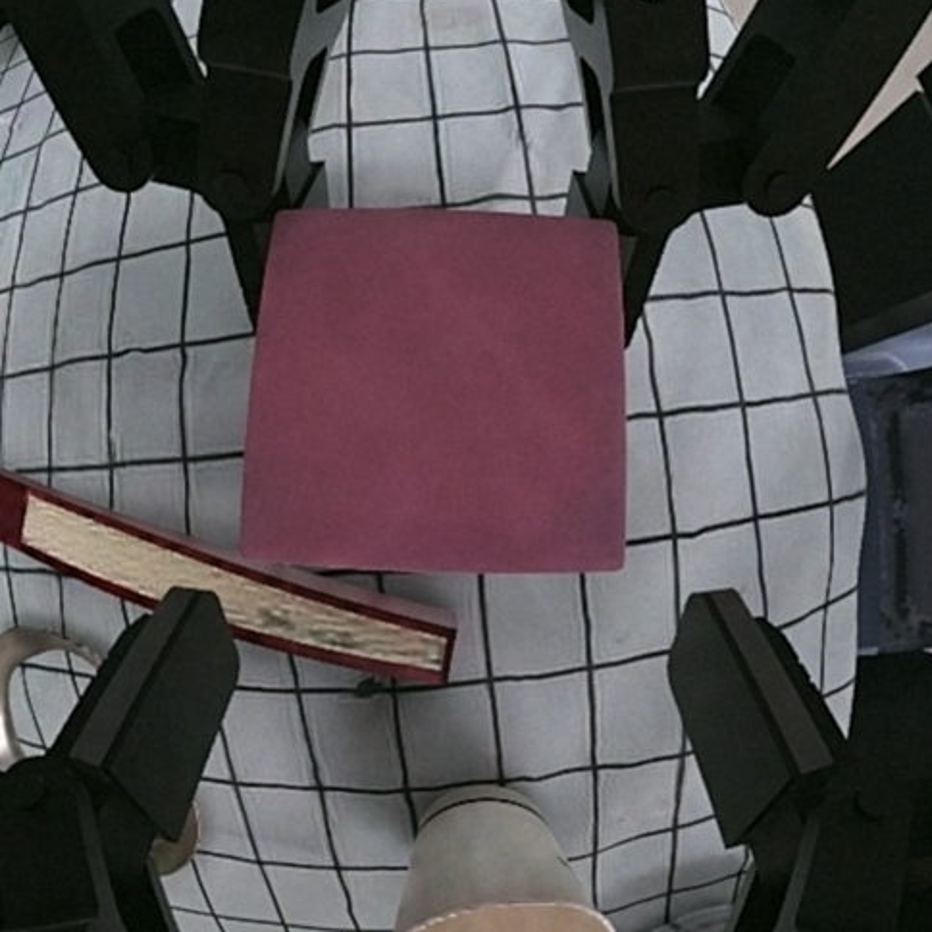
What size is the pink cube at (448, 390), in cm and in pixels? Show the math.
True size ≈ 5.0 cm
Opposite edges: (250, 384), (625, 397)
Size in the image = √((625 - 250)² + (397 - 384)²) = 375 px
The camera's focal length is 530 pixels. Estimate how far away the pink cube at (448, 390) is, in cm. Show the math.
Distance from the camera = focal length × true size / size in the image = 530 × 5.0 / 375 = 7.1 cm
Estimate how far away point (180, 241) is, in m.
0.207
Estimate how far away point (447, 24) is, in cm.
22.5
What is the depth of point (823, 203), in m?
0.386
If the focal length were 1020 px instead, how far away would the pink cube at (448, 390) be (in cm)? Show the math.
Distance from the camera = focal length × true size / size in the image = 1020 × 5.0 / 375 = 13.6 cm
